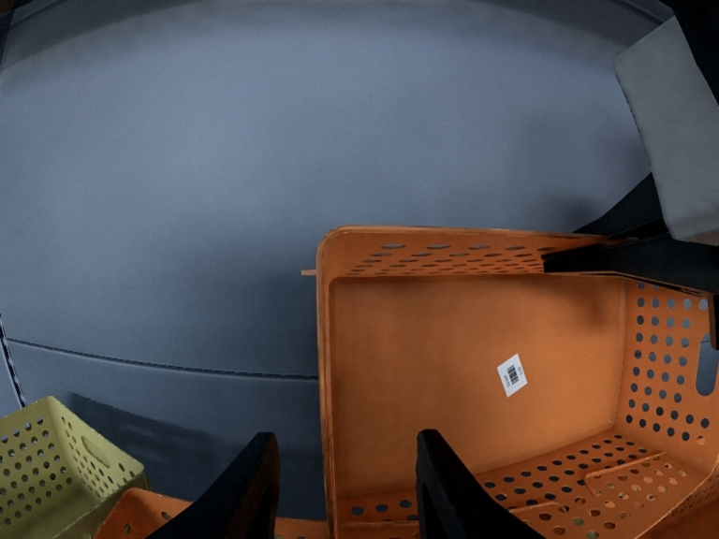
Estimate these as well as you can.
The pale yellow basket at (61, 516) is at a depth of 19.7 centimetres.
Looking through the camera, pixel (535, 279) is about 22.6 centimetres away.
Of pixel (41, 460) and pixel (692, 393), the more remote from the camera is pixel (41, 460).
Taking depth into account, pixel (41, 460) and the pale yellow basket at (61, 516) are 6.2 centimetres apart.
